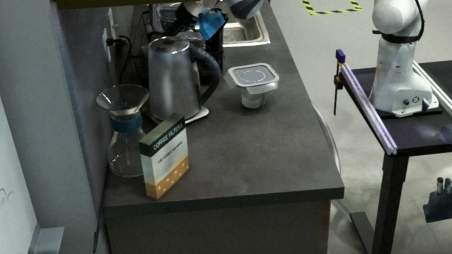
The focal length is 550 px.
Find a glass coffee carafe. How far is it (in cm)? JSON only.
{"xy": [115, 100], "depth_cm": 141.6}
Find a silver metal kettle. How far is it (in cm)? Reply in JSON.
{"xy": [181, 81], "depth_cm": 157.1}
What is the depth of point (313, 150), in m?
1.513
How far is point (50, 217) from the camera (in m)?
1.326
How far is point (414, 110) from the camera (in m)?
1.761
